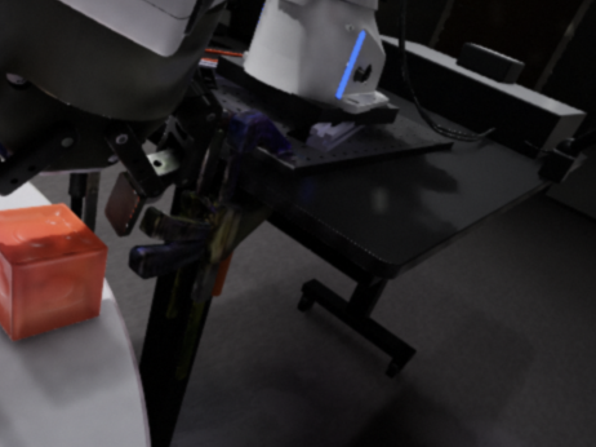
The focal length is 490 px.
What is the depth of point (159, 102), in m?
0.18
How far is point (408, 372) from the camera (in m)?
1.57
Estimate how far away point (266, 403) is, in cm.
128.9
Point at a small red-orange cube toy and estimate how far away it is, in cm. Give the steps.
Pixel: (53, 280)
Opposite edges: (34, 206), (48, 330)
Size in the image = √((48 − 34)² + (330 − 206)²) = 125 px
Real size ≈ 7.4 cm
Distance = focal length × real size / size in the image = 490 × 7.4 / 125 = 29.0 cm
